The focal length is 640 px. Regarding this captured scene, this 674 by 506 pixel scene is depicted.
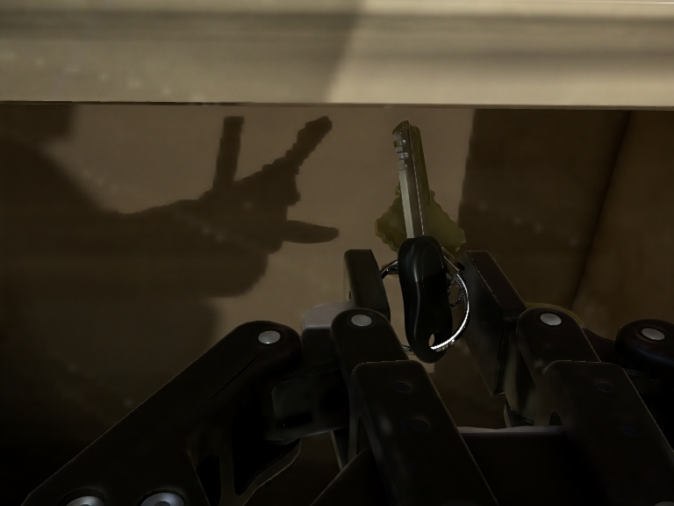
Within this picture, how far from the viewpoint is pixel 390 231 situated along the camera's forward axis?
0.174 m

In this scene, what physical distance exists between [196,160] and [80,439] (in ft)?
0.560

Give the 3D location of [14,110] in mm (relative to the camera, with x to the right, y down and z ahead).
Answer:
(-113, -50, 226)

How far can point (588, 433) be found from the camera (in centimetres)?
9.0

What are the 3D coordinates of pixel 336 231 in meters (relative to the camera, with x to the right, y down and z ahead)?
(0.000, -0.009, 0.260)

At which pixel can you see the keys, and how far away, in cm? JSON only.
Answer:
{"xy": [422, 293], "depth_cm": 15.7}

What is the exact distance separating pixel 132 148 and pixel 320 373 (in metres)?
0.149

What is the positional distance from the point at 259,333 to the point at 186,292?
6.30 inches

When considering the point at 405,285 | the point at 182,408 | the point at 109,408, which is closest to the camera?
the point at 182,408

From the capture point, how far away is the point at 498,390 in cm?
14.4

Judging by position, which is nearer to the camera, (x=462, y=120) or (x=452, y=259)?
(x=452, y=259)

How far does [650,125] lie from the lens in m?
0.224

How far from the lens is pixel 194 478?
3.39 inches

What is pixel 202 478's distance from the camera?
0.107m

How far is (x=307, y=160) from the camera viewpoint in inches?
9.53

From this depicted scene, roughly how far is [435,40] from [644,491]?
0.074 meters

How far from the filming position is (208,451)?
0.100 meters

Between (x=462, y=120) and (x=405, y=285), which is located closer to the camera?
(x=405, y=285)
